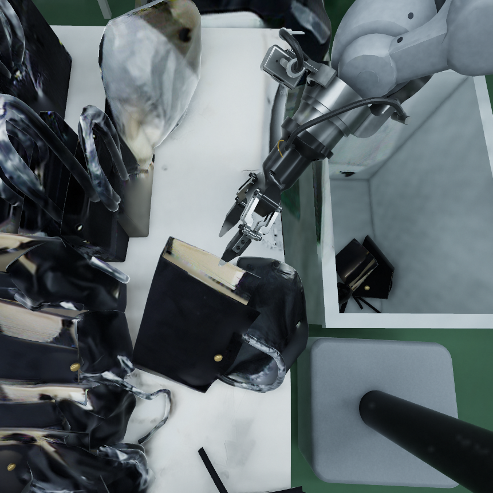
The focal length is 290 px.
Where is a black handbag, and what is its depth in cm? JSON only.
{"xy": [189, 347], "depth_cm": 48.7}
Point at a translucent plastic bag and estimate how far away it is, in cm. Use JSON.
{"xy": [146, 71], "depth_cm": 54.6}
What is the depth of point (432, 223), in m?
1.002
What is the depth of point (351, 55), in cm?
28.1
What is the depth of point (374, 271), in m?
1.250
